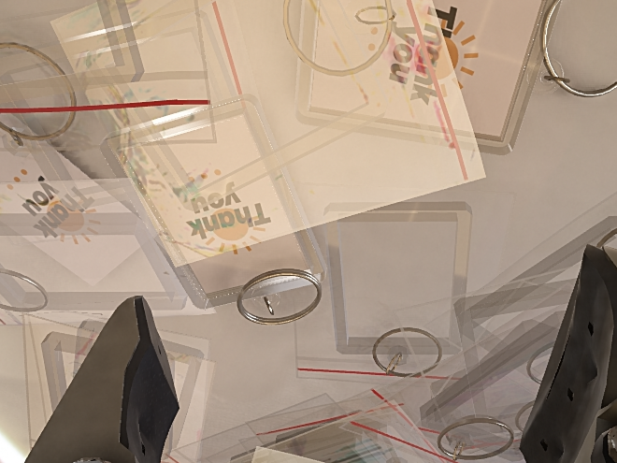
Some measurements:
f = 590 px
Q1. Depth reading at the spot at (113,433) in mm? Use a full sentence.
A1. Measured from the camera, the spot at (113,433) is 94 millimetres away.

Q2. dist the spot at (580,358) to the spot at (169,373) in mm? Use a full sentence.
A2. Measured in 3D, the distance from the spot at (580,358) to the spot at (169,373) is 81 millimetres.

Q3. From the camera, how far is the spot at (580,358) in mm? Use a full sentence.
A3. The spot at (580,358) sits 96 millimetres from the camera.

